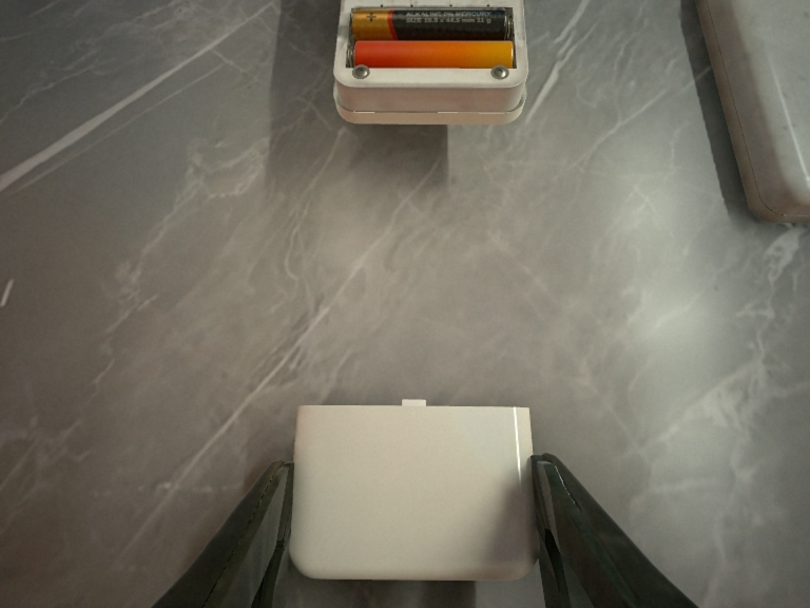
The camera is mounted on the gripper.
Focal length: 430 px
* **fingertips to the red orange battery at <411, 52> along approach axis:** 7.0 cm
